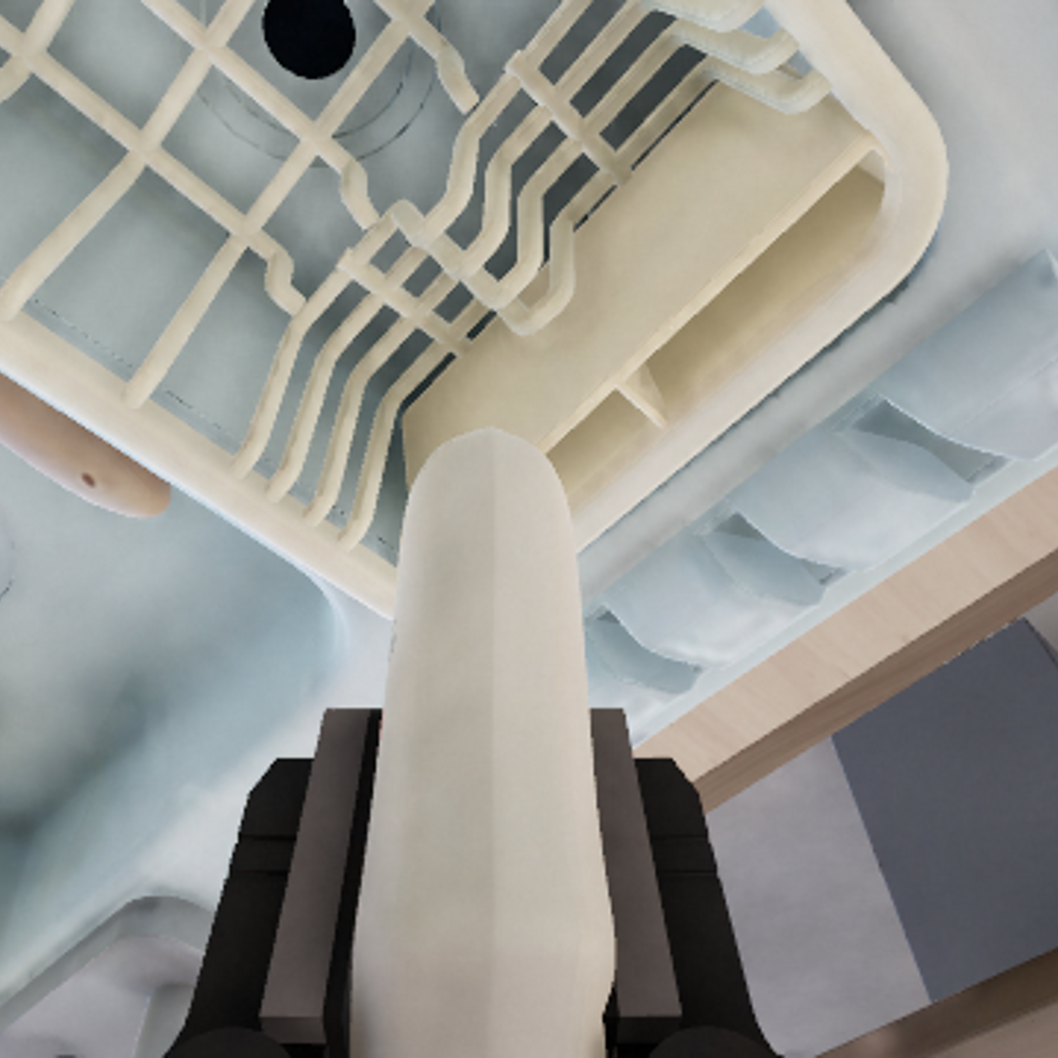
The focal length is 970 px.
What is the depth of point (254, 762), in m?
0.233
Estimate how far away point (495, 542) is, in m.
0.103
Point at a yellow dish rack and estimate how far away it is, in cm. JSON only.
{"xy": [721, 274], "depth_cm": 15.6}
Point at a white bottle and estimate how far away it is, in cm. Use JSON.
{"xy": [527, 953], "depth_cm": 7.2}
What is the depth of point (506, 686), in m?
0.092
